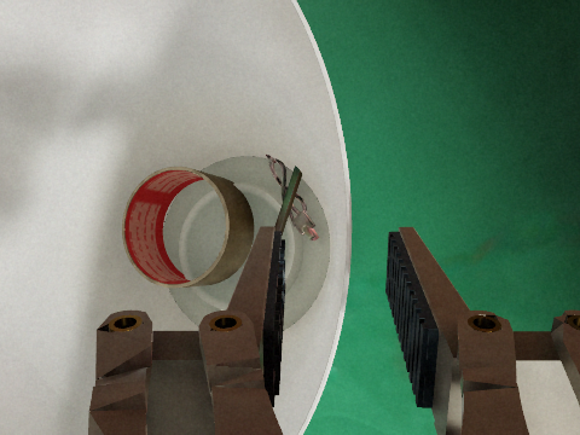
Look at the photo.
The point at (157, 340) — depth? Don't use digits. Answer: eleven centimetres
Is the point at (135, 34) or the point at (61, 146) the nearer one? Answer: the point at (135, 34)
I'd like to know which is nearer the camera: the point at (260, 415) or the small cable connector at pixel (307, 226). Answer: the point at (260, 415)
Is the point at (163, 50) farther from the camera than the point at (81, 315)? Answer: no
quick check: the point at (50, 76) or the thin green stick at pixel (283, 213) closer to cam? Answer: the point at (50, 76)
